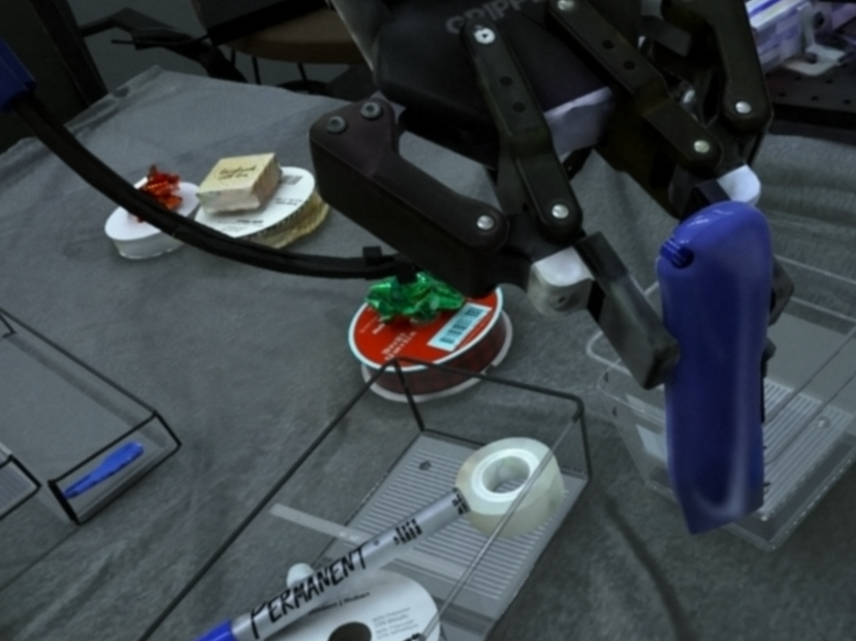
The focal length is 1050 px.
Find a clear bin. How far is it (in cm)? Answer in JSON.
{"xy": [849, 410], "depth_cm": 47.7}
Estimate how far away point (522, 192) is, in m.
0.269
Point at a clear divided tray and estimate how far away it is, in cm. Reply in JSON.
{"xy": [38, 437], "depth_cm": 68.2}
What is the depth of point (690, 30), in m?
0.303
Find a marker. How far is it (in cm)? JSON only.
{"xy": [276, 612], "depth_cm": 46.6}
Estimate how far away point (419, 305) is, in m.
0.642
